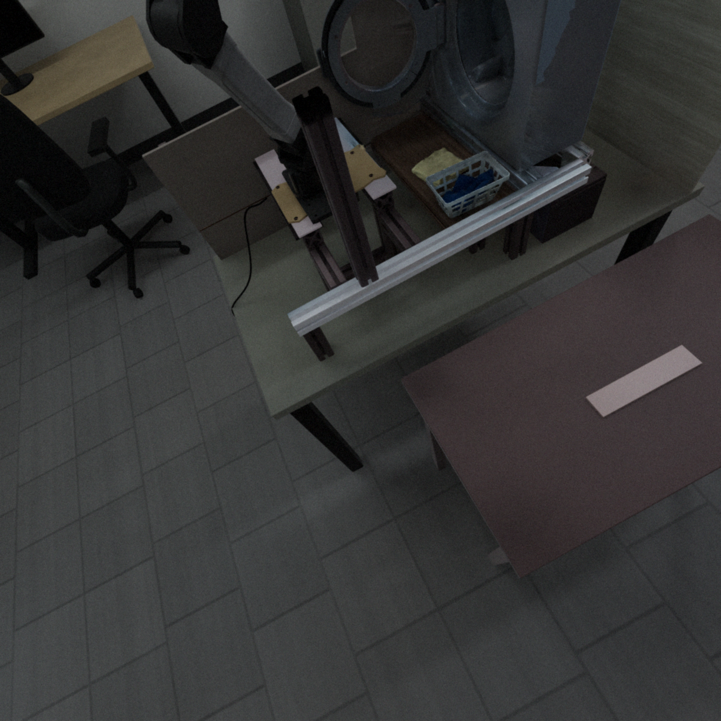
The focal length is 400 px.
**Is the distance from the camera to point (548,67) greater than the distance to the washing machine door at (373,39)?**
nope

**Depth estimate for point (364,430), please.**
161.4 cm

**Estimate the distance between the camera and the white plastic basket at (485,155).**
86.9 cm

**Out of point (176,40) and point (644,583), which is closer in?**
point (176,40)

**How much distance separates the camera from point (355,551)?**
141.1 cm

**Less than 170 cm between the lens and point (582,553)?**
yep

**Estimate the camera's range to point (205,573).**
149.0 cm

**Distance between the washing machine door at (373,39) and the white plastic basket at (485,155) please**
34.8 cm

